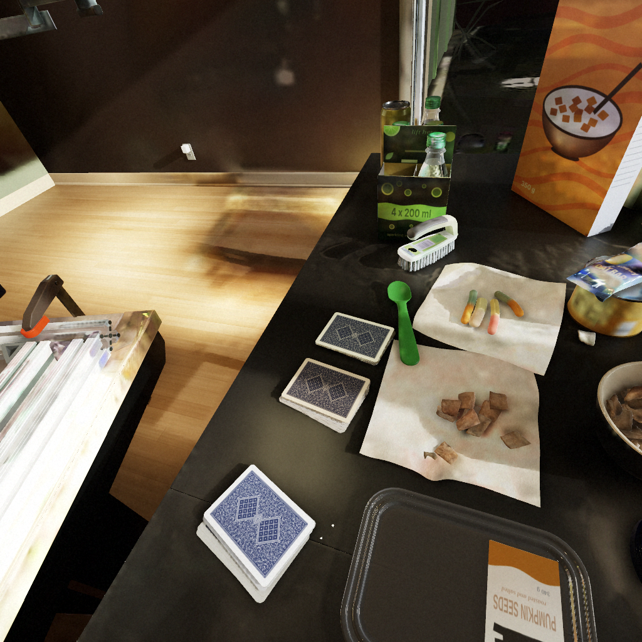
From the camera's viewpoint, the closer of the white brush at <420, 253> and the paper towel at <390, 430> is the paper towel.
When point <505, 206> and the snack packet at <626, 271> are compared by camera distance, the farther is point <505, 206>.
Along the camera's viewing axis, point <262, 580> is 301 mm out.
